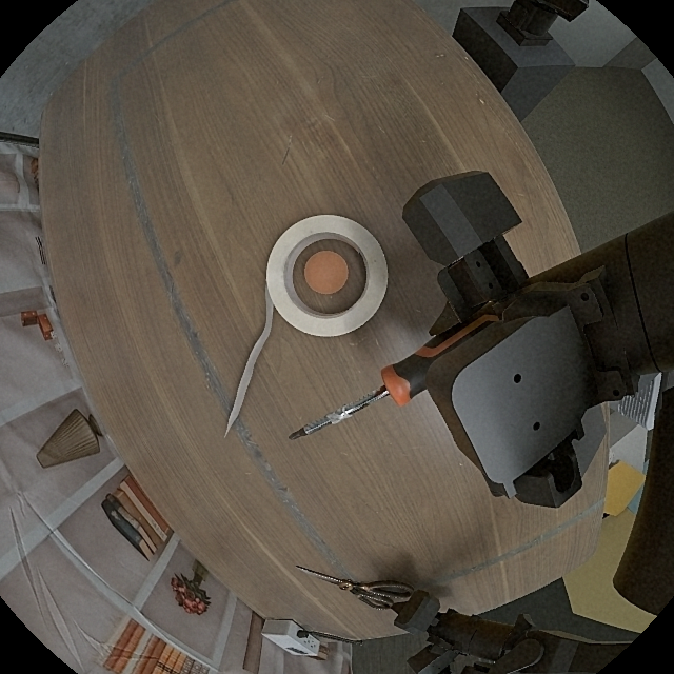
greater camera distance (the masking tape seen at [326, 323], the white power strip box seen at [281, 636]): the white power strip box
the scissors seen at [359, 594] ↔ the orange ball seen at [320, 274] distance: 504 millimeters
which farther the orange ball seen at [320, 274] vs the scissors seen at [359, 594]: the scissors
far object the point at [402, 74] vs the point at [468, 290]: the point at [402, 74]
